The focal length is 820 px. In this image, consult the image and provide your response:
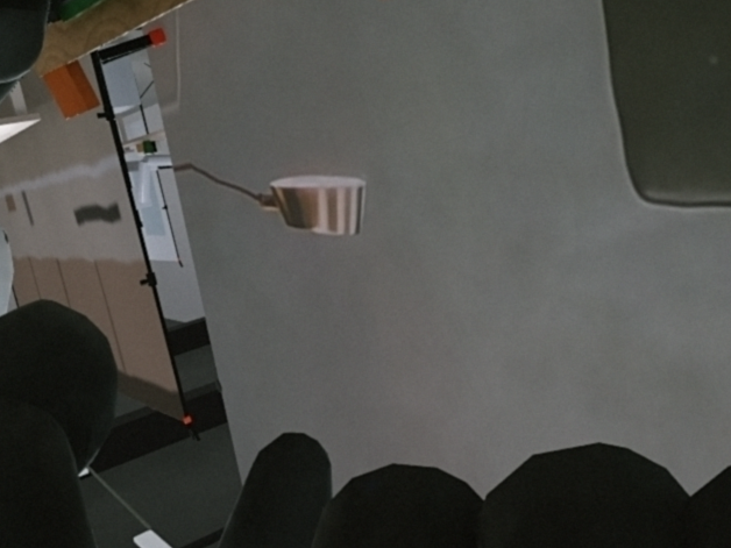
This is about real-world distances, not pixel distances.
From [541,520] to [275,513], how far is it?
8.0 cm

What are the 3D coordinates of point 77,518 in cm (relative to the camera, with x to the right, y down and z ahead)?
(-2.4, 2.1, 6.9)

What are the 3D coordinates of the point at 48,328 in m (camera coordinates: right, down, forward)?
(-0.037, 0.006, 0.094)

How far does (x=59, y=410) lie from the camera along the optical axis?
0.086m

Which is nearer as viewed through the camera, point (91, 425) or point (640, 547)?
point (640, 547)

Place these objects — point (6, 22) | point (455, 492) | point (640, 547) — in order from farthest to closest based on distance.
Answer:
point (6, 22) → point (455, 492) → point (640, 547)

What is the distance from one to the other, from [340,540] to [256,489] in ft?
0.216

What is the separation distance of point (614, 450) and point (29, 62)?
174mm

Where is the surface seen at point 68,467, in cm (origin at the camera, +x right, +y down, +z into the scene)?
(-2.8, 1.8, 7.6)

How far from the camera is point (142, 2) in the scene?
327mm

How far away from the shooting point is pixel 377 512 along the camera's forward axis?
75 millimetres

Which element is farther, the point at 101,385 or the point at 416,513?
the point at 101,385

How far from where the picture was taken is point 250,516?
13.5cm

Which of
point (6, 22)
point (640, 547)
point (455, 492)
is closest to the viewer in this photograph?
point (640, 547)

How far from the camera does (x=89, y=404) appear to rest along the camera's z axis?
0.307 ft

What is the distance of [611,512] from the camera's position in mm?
61

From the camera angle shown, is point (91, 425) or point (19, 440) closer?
point (19, 440)

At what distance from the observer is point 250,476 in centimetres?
13.8

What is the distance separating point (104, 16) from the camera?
351mm

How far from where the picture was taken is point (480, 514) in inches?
2.96

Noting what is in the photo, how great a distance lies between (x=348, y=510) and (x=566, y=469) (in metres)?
0.022

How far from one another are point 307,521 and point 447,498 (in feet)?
0.204
